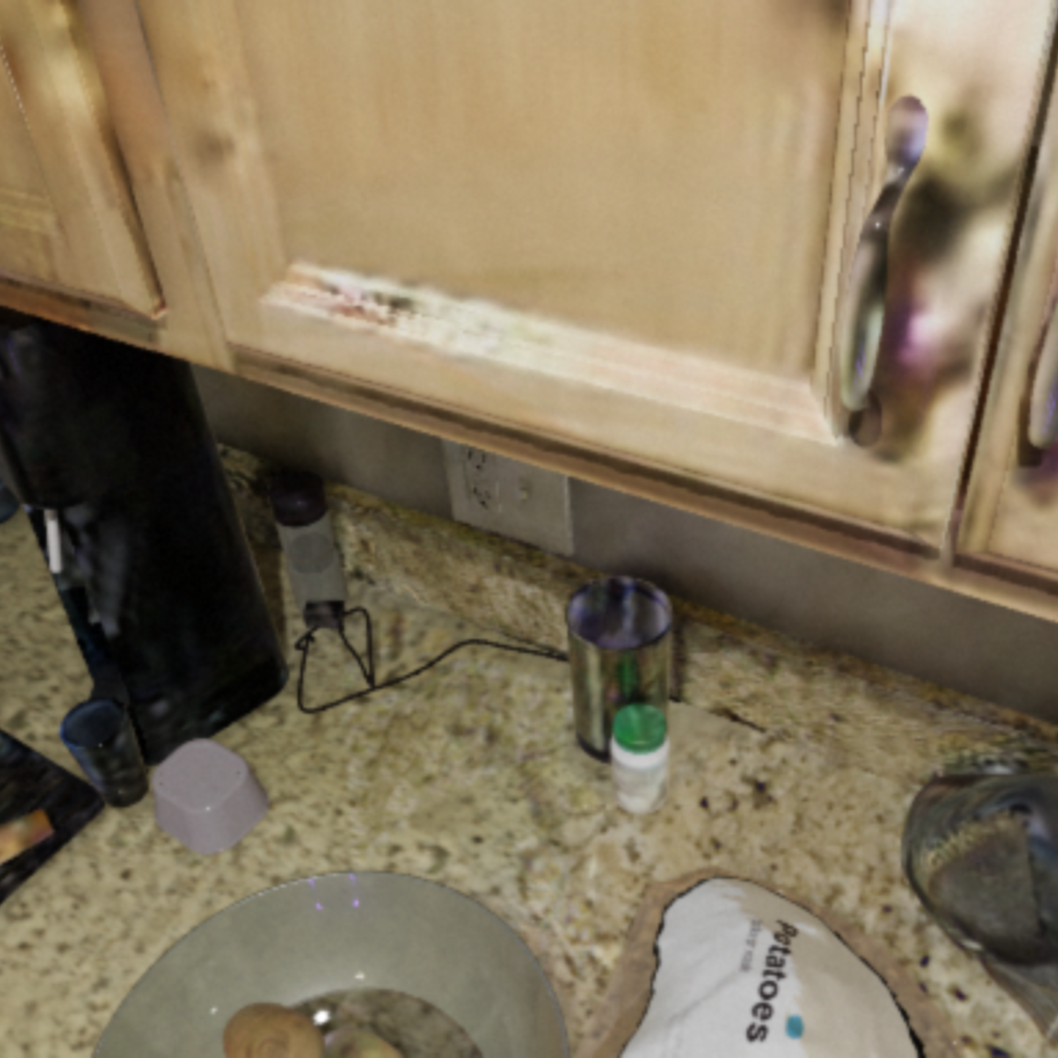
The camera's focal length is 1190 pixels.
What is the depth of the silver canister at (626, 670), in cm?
94.7
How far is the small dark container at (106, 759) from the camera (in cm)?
100.2
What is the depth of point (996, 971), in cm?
83.7
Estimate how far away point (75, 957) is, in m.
0.90
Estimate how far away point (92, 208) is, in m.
0.57
